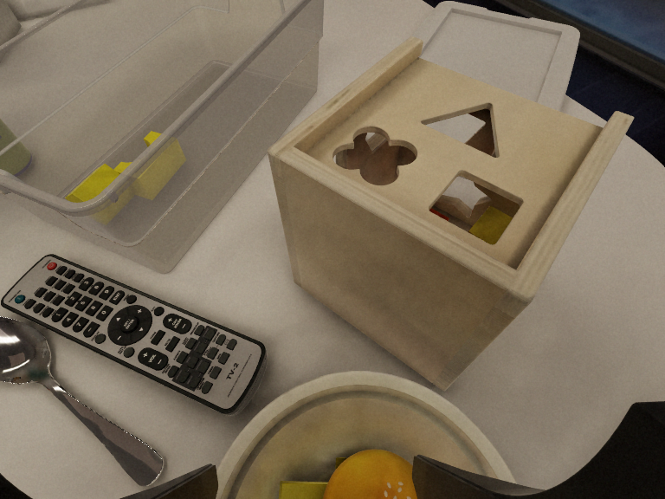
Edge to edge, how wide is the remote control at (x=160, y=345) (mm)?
51
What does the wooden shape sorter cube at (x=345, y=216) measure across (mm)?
140
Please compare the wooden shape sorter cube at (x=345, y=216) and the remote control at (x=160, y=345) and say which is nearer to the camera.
wooden shape sorter cube
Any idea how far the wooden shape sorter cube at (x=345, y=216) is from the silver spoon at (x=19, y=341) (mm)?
269
